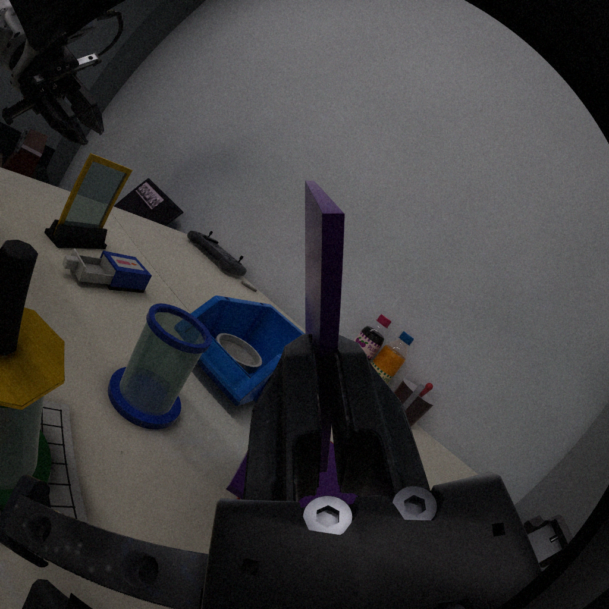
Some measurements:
| the jar at [136, 401]-to-dark grey remote controller at [212, 247] depth gap (m) | 0.62 |
| distance camera to pixel [60, 489] (m) | 0.11 |
| the blue box at [124, 277] depth (from camera) (m) | 0.36 |
| range to pixel [389, 398] (m) | 0.07 |
| depth to pixel [154, 430] (m) | 0.21 |
| less depth (pixel [228, 427] vs pixel [269, 336]) | pixel [228, 427] |
